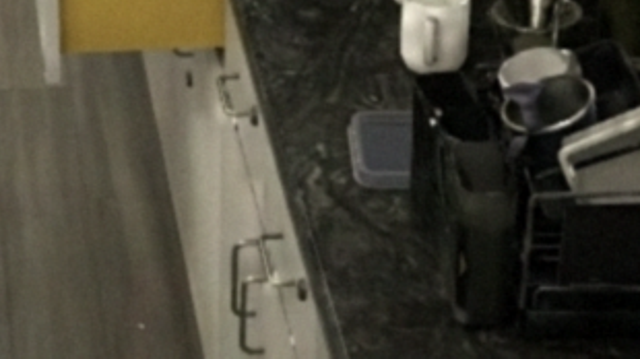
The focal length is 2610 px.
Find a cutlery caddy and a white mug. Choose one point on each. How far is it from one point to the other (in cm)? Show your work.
Cutlery caddy: at (484, 215), depth ≈ 248.1 cm
White mug: at (432, 11), depth ≈ 299.3 cm
Offset in the image plane ≈ 19.2 cm
Depth offset = 299.3 - 248.1 = 51.2 cm
Total distance = √(offset in the image plane² + depth offset²) = √(19.2² + 51.2²) = 54.7 cm
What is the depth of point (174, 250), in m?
4.379
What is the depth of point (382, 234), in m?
2.715
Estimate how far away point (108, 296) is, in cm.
425.4
